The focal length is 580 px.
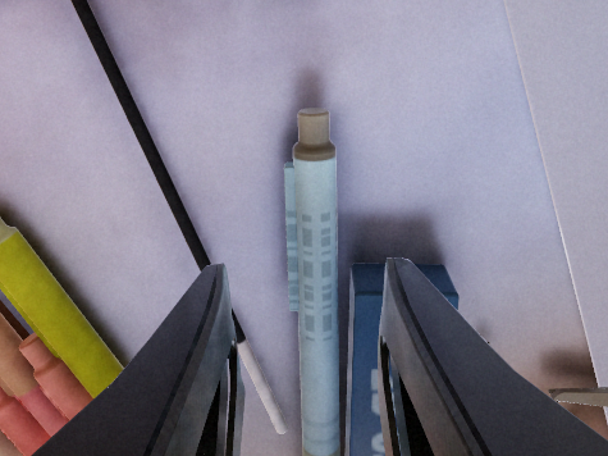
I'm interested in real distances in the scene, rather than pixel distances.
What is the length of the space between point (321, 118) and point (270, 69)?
0.017 m

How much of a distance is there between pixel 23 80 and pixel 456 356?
0.109m

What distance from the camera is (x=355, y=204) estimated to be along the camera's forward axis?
0.138 m

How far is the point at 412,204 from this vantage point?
13.8 cm

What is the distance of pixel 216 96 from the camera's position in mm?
128

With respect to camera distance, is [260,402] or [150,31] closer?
[150,31]

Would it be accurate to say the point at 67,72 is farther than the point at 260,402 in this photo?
No

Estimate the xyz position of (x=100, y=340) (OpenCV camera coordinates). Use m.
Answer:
(-0.050, 0.027, 0.149)

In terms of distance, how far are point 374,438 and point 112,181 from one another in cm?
8.7

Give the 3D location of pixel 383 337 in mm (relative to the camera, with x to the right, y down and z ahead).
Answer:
(12, 16, 95)

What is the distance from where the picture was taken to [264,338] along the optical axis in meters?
0.154

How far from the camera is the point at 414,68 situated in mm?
125

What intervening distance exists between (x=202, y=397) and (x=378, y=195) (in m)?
0.076

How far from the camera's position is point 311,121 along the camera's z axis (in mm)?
121

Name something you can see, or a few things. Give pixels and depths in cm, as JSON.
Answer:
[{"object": "yellow green writing utensil", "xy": [83, 356], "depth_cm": 14.5}, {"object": "light blue pen", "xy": [320, 295], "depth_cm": 13.7}]

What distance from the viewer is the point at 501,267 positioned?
0.145 m

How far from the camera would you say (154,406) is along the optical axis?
6.3 cm
